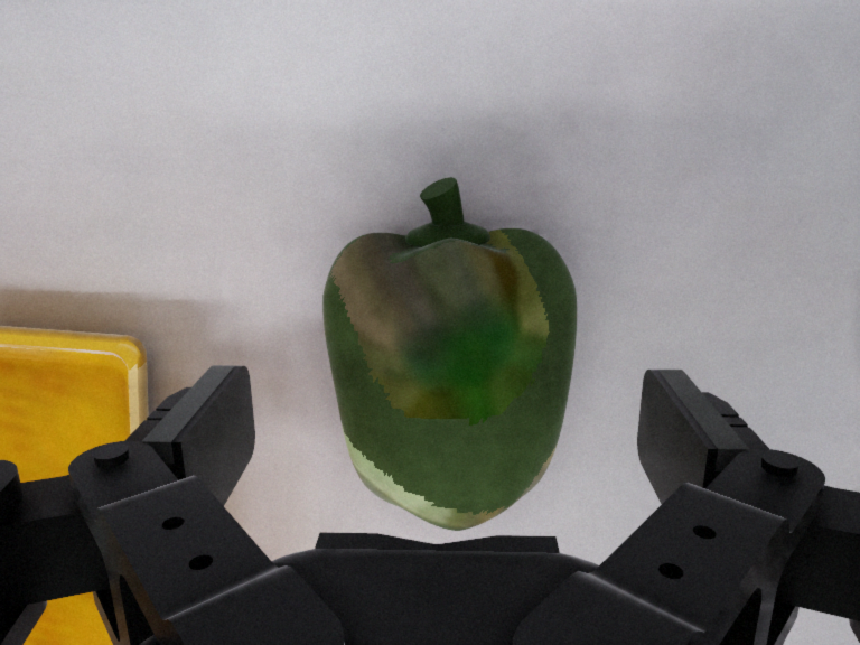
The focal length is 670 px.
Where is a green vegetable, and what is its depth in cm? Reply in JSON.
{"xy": [496, 312], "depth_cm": 14.5}
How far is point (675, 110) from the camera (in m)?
0.182
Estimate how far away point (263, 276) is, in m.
0.200
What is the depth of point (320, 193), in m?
0.192
